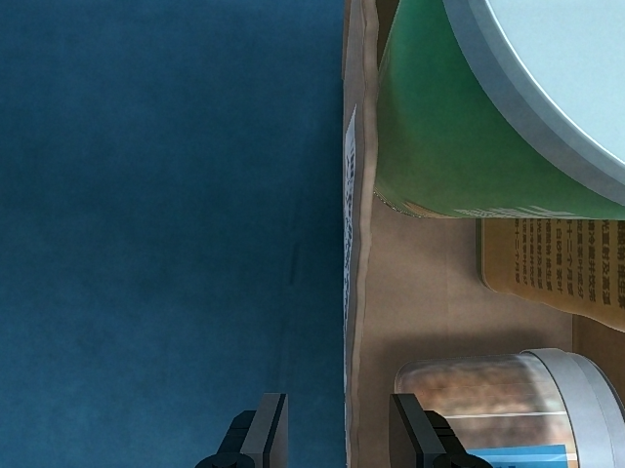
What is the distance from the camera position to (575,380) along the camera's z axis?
192mm

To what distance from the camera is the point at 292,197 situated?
0.254 m

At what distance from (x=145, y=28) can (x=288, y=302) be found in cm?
16.9

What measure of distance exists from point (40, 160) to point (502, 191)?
10.16 inches

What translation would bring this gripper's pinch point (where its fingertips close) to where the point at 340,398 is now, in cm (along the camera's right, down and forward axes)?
(0.8, 3.7, 13.1)

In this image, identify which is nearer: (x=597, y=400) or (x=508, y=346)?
(x=597, y=400)

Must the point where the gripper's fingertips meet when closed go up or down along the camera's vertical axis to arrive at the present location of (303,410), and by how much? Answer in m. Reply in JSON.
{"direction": "down", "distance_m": 0.044}

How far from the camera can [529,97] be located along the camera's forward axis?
46 mm

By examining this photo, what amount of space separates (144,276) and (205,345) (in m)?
0.052

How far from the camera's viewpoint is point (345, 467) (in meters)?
0.263

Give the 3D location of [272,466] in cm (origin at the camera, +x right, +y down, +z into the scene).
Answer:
(-0.9, 5.3, 10.4)

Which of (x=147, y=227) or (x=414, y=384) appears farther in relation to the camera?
(x=147, y=227)

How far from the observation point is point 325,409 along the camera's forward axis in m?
0.261

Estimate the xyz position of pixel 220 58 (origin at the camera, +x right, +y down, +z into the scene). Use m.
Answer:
(-0.050, -0.096, 0.251)

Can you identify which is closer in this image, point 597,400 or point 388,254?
point 597,400

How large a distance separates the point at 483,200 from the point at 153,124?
20.8cm

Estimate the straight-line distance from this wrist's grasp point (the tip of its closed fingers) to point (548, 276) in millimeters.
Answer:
94

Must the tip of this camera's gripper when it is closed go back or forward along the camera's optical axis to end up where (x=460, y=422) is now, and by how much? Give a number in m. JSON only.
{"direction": "forward", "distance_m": 0.058}

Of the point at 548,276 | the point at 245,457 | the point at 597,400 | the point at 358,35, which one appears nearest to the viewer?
the point at 245,457

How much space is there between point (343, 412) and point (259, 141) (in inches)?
6.31

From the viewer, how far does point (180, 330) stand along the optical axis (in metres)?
0.261

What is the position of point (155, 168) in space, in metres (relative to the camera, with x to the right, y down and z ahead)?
(-0.087, -0.036, 0.256)

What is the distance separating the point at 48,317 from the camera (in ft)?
0.866

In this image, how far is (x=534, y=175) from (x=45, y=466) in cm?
31.2

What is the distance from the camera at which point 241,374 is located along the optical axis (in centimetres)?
26.2

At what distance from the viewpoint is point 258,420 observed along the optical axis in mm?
115

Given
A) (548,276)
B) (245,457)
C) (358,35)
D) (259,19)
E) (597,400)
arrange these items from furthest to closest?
1. (259,19)
2. (597,400)
3. (548,276)
4. (358,35)
5. (245,457)
